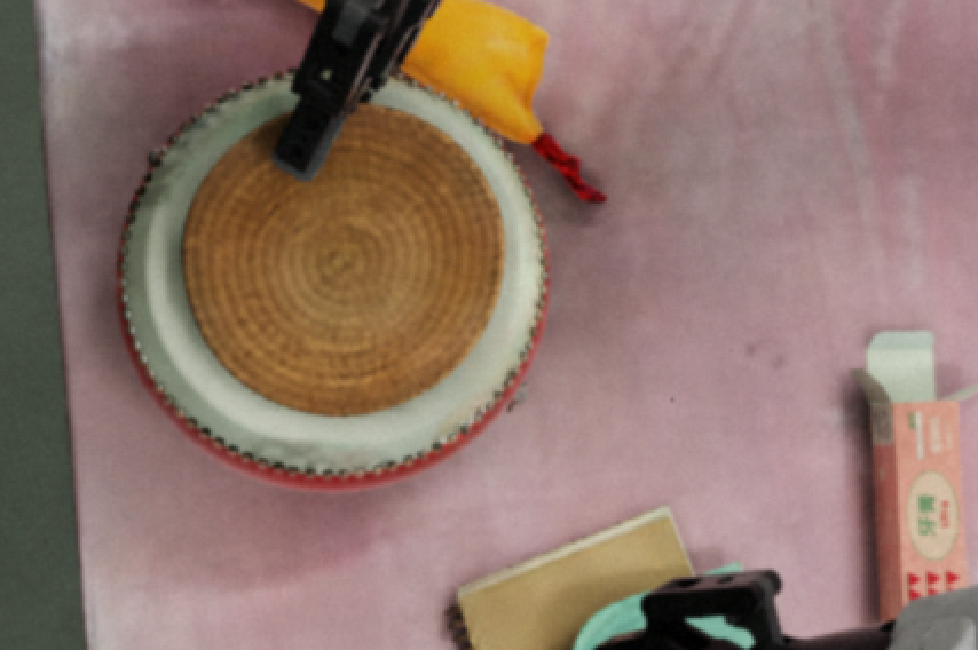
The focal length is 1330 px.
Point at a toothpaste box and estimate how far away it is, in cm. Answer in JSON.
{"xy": [908, 568], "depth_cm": 81.2}
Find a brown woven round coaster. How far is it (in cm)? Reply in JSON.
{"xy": [381, 305], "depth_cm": 65.8}
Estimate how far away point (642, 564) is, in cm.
79.8
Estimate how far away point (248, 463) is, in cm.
67.3
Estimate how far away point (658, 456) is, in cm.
82.7
